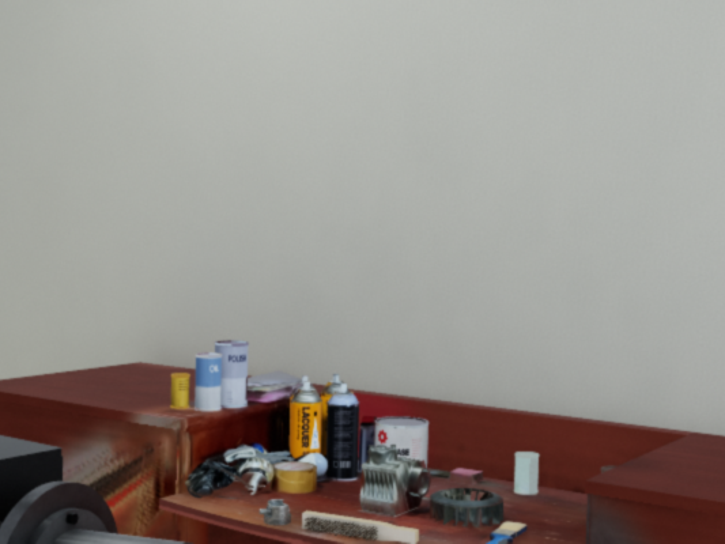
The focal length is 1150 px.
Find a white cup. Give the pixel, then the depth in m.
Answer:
(523, 464), 2.331 m

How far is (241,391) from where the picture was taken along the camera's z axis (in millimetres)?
2426

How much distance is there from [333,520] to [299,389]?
0.493 meters

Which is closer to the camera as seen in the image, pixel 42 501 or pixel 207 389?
pixel 42 501

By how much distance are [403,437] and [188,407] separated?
45.5cm

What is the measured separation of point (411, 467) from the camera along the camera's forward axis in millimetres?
2175

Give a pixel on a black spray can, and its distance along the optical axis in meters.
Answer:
(346, 429), 2.416 meters

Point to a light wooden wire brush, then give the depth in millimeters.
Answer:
(351, 528), 1994 millimeters

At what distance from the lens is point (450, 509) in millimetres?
2111

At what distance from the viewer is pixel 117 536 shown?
101.4 cm

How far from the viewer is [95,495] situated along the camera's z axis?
3.559ft

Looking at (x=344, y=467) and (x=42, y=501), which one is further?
(x=344, y=467)

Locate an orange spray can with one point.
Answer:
[305,437]

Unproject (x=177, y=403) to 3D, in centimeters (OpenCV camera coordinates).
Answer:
(-38.5, 27.3, 239.2)

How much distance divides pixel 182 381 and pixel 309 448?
30.2 centimetres

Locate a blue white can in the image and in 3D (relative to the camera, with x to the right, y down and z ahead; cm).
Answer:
(211, 399), at (-31.2, 26.3, 237.3)

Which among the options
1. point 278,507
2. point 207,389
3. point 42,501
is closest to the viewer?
point 42,501

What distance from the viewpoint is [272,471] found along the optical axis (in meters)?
2.314

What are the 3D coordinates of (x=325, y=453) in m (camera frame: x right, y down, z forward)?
(-0.079, 0.390, 2.467)

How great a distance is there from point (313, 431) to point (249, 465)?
7.52 inches

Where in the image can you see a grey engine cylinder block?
(389, 490)

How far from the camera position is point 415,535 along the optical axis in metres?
1.951

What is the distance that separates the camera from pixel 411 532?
1.953 meters
